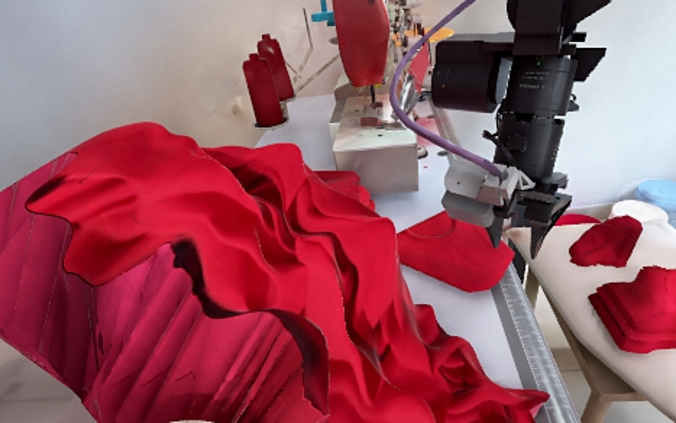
Operator: Quick one: depth of pixel (x=652, y=387)? Measure in mm. Leave out the unit.
Robot: 562
Operator: I want to know how far pixel (x=219, y=339) is from the camera. Measure in mm. Leave out the unit.
Robot: 207
Operator: Is the gap between the camera and pixel (x=408, y=87) smaller than 1000 millimetres? (yes/no)
Robot: Yes
Operator: Let me know whether pixel (x=368, y=154) is farther from the camera than 760 millimetres. (yes/no)
Robot: No
Operator: Which object has the greater depth, pixel (x=324, y=248) or pixel (x=414, y=173)?
Robot: pixel (x=414, y=173)
Operator: Can you tell how far pixel (x=64, y=316) is from the camera? Measure in mm. Leave out the unit.
Robot: 227
Operator: If you stretched a string from pixel (x=324, y=248) straight to pixel (x=368, y=154), how long would it be? Measure in mm. Leave out the unit.
Robot: 359
